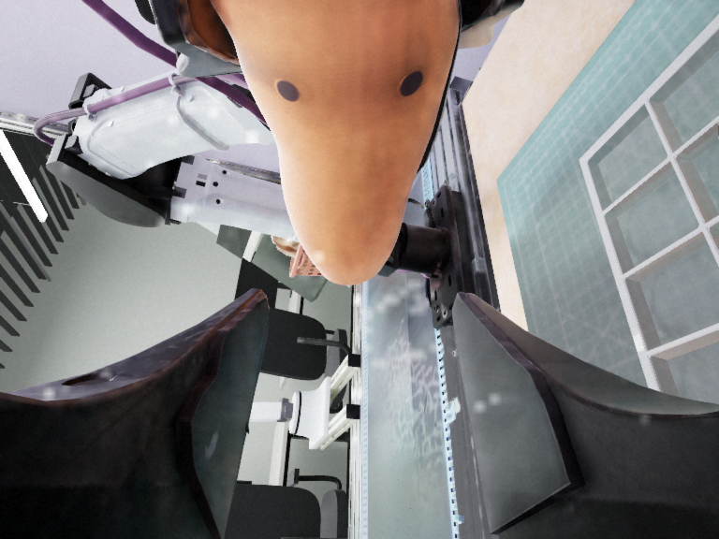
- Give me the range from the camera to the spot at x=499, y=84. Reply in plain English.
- Estimated at 0.548 m.
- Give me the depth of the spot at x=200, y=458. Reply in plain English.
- Close to 0.094 m.
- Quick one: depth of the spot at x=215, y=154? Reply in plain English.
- Somewhere near 0.858 m.
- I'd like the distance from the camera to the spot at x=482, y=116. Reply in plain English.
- Depth: 0.581 m.
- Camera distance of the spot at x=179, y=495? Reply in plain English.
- Somewhere near 0.091 m.
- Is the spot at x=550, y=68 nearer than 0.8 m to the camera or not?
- Yes.
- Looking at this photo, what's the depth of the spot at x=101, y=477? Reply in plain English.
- Somewhere near 0.065 m.
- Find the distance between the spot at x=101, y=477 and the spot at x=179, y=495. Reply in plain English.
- 0.031 m
